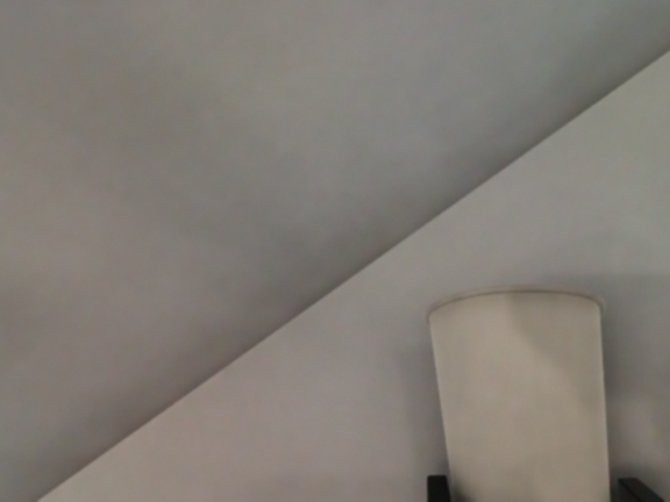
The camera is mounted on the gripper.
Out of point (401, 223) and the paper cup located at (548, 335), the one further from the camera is point (401, 223).
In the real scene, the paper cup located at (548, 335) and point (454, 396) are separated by 4.0 centimeters, point to point.
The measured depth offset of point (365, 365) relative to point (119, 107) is 6.3 centimeters.
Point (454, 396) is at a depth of 17.4 centimeters.
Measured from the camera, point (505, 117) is 27.5 centimeters away.
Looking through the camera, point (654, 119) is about 24.5 centimeters away.
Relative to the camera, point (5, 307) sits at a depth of 24.5 centimeters.
